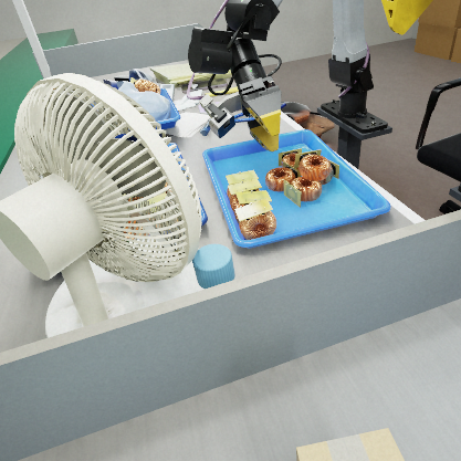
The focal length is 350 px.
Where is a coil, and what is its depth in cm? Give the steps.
Position in the image: (320, 167)
Edge pixels: (298, 168), (330, 163)
Size in the image = sqrt((330 - 298)^2 + (168 - 163)^2) = 32 px
Physical size ≈ 5.5 cm
Distance = focal length * physical size / size in the image = 350 * 5.5 / 32 = 60.2 cm
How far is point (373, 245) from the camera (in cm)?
32.0
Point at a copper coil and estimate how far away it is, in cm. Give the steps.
Position in the image: (263, 226)
Edge pixels: (238, 227), (273, 214)
Size in the image = sqrt((273 - 238)^2 + (227 - 214)^2) = 37 px
Physical size ≈ 5.4 cm
Distance = focal length * physical size / size in the image = 350 * 5.4 / 37 = 51.1 cm
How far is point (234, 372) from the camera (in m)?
0.359
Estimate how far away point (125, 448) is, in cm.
32.7
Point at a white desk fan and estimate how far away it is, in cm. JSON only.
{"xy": [85, 255], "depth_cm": 35.9}
